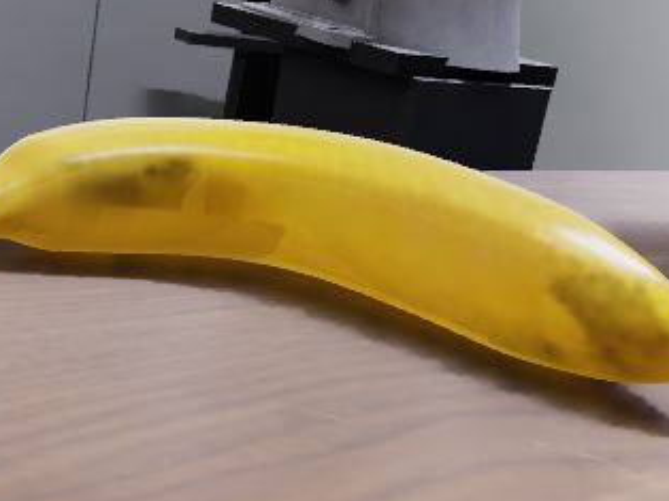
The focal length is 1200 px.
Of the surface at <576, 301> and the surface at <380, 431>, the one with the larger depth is the surface at <576, 301>.
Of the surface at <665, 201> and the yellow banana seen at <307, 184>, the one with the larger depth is the surface at <665, 201>.
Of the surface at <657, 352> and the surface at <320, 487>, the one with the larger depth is the surface at <657, 352>.
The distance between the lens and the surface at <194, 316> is 25.2 cm.
